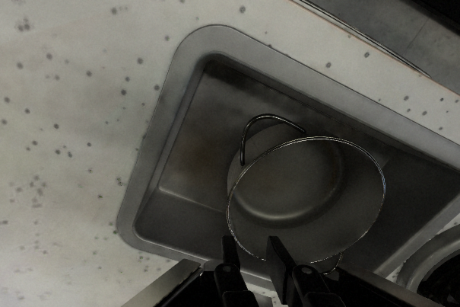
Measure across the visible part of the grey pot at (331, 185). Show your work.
Real size ≈ 13.3 cm
Opposite edges: (228, 170), (373, 223)
Size in pixels = sqrt((373 - 228)^2 + (223 - 170)^2) = 154 px
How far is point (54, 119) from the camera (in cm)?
17.4
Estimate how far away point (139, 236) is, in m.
0.222
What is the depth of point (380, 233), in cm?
24.8
